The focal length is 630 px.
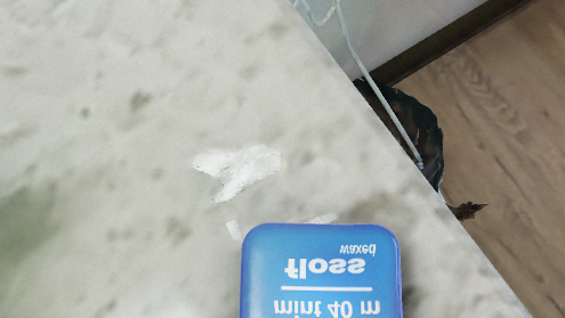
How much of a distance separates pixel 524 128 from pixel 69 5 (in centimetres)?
103.0

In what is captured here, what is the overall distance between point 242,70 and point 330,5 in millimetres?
628

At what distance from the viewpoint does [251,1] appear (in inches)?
7.92

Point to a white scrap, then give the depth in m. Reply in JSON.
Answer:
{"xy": [232, 169], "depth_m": 0.179}

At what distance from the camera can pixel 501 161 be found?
108.6cm

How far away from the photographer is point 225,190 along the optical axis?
17.4 cm

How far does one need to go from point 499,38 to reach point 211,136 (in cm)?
109.7

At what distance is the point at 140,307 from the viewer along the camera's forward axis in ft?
0.549

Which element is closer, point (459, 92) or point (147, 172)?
point (147, 172)

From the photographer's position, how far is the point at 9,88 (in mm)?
192

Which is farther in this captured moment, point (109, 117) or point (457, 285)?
point (109, 117)

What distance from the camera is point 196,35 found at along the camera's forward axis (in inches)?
7.77

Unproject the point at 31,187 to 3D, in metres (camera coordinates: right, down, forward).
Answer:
(-0.071, 0.008, 0.181)

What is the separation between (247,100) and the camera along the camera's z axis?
0.619 ft

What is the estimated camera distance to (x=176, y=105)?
0.189 meters

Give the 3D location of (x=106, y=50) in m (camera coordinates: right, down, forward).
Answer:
(-0.053, -0.033, 0.196)

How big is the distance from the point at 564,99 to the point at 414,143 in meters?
0.390

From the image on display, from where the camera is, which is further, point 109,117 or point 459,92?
point 459,92
